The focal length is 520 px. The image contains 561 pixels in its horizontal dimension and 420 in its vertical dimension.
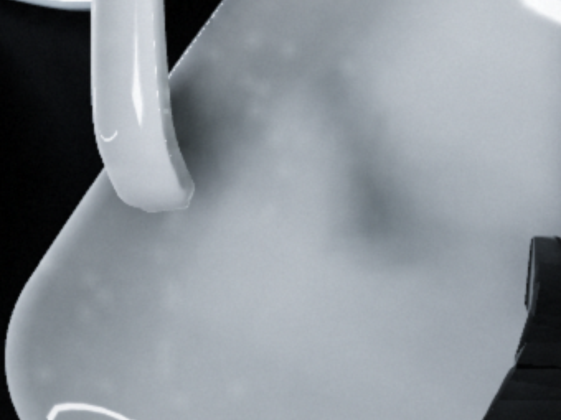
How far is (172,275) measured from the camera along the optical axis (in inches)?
5.66

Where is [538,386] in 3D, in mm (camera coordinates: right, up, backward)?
(31, -21, -60)

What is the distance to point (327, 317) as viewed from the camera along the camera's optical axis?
0.14m

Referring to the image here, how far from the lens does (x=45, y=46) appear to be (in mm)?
151

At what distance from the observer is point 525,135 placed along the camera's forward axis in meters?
0.11

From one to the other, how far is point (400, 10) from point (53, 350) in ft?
0.37

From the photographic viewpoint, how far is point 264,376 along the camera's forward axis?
0.15m

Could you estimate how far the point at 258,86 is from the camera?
126 millimetres

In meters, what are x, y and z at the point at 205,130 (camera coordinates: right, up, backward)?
(-0.016, 0.019, -0.130)

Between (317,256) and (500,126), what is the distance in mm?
56

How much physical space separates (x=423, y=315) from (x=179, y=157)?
0.07 metres

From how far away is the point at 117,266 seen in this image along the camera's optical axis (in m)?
0.14

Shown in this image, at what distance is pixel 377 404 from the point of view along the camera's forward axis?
0.461ft

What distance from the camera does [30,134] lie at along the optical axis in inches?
6.22

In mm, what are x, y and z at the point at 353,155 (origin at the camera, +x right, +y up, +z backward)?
(19, 14, -127)

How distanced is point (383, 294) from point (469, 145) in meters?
0.04

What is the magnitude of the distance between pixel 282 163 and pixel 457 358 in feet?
0.22
